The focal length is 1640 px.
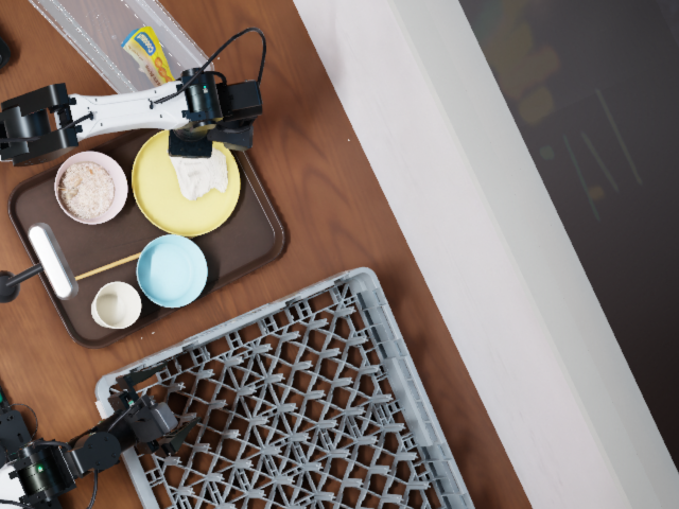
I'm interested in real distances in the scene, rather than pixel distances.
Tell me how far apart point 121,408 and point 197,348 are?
28.5cm

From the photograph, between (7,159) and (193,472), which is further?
(193,472)

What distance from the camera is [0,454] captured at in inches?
100.73

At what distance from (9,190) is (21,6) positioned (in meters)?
0.308

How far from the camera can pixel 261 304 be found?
276.9cm

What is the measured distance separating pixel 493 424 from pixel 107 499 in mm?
693

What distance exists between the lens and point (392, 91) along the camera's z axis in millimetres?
2657

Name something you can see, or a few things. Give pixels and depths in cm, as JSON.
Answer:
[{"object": "small white cup", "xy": [126, 305], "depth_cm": 267.2}, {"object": "yellow plate", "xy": [195, 220], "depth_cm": 274.1}, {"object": "clear plastic container", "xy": [37, 3], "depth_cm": 270.5}, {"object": "pale pink bowl", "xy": [116, 170], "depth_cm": 267.7}, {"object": "grey dishwasher rack", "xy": [393, 365], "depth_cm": 278.0}, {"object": "blue bowl", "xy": [171, 267], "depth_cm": 271.6}]

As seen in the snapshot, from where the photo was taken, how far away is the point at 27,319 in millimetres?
2640

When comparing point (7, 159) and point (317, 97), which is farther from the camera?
point (317, 97)

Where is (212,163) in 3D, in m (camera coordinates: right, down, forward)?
(-0.213, -0.152, 2.749)

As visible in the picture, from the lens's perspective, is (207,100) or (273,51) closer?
(207,100)

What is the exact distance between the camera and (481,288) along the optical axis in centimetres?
268.2

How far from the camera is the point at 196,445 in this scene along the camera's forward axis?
2656mm

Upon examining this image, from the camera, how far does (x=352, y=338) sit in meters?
2.763

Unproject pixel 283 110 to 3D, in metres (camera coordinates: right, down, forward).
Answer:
(-0.096, -0.248, 2.824)

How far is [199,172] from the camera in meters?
2.743

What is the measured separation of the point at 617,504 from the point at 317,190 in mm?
735
